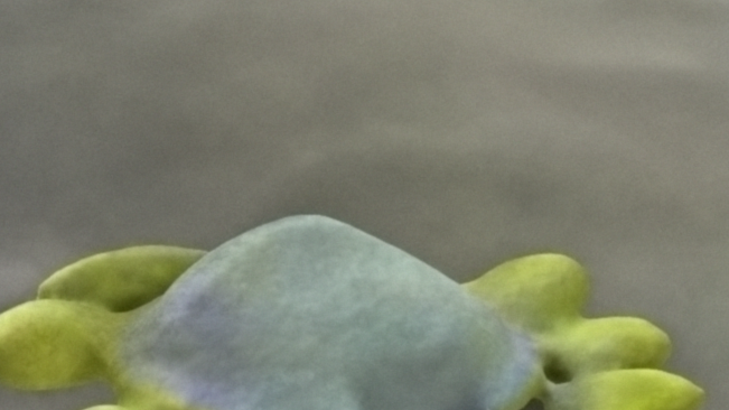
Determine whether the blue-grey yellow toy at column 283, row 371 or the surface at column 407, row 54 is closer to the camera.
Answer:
the blue-grey yellow toy at column 283, row 371
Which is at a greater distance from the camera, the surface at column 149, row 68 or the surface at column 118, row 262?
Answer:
the surface at column 149, row 68
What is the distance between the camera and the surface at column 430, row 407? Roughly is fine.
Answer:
19 centimeters
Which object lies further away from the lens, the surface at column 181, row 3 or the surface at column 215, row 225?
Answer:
the surface at column 181, row 3
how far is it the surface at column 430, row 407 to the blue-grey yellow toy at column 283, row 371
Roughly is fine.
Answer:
3 centimeters
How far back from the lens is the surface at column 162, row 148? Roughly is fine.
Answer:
28 centimeters
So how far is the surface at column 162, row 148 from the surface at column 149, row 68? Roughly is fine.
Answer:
3 centimeters
